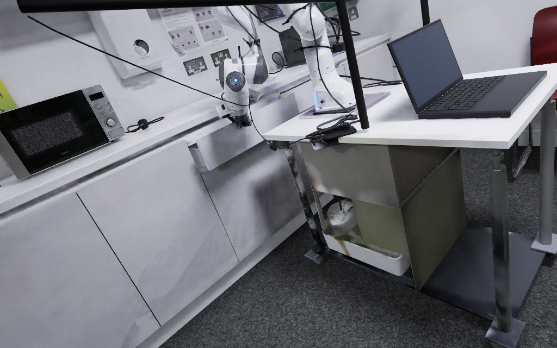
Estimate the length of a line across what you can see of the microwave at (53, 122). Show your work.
Real span ≈ 24.5 cm
Edges: (44, 100), (69, 159)
Span in the image = √((69 - 44)² + (159 - 100)²) = 64 px
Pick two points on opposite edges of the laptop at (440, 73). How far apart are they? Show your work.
Real span ≈ 35.9 cm
Edges: (388, 48), (515, 110)
Span in the image = √((515 - 388)² + (110 - 48)²) = 141 px
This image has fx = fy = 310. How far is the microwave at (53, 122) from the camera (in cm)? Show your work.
Depth = focal length × real span / span in the image = 310 × 24.5 / 64 = 118.7 cm
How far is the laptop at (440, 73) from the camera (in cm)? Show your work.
Depth = focal length × real span / span in the image = 310 × 35.9 / 141 = 78.9 cm
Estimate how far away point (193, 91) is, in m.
1.95
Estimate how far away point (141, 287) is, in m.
1.28
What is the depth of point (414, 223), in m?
1.11
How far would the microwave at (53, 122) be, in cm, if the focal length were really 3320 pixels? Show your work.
Depth = focal length × real span / span in the image = 3320 × 24.5 / 64 = 1270.9 cm
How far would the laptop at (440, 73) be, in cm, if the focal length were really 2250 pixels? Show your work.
Depth = focal length × real span / span in the image = 2250 × 35.9 / 141 = 572.9 cm
